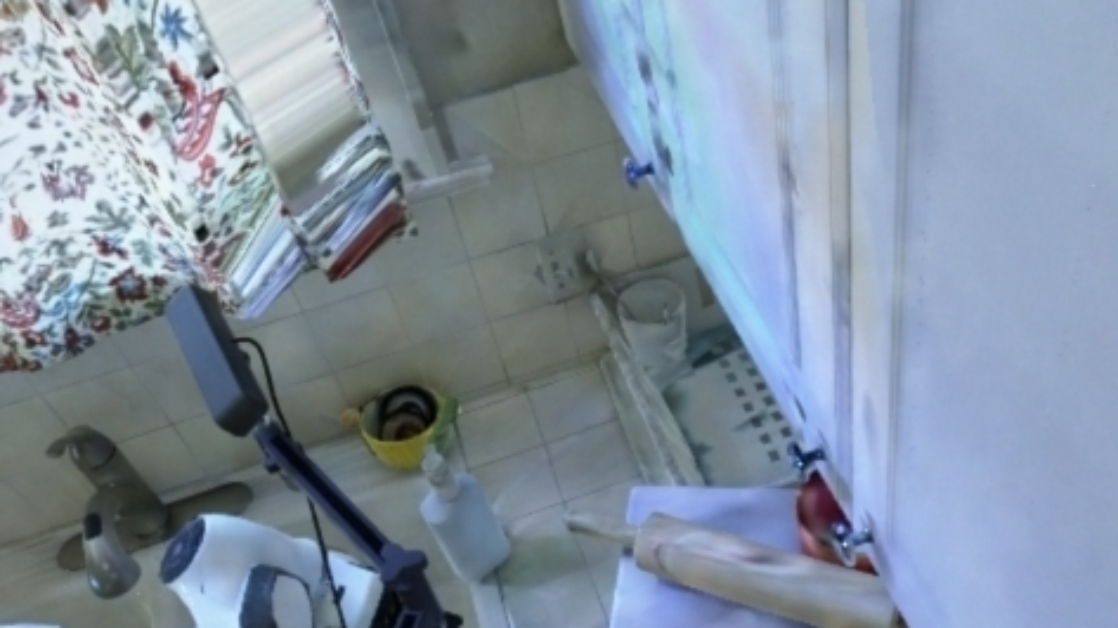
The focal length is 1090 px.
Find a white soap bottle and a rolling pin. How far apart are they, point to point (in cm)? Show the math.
White soap bottle: at (483, 541), depth ≈ 134.1 cm
Rolling pin: at (691, 560), depth ≈ 104.7 cm
Difference across the image ≈ 25.7 cm
Depth difference = 134.1 - 104.7 = 29.4 cm
Distance = √(difference across the image² + depth difference²) = √(25.7² + 29.4²) = 39.0 cm
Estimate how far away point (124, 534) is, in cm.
147.8
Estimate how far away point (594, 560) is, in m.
1.375
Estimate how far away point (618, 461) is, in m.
1.478
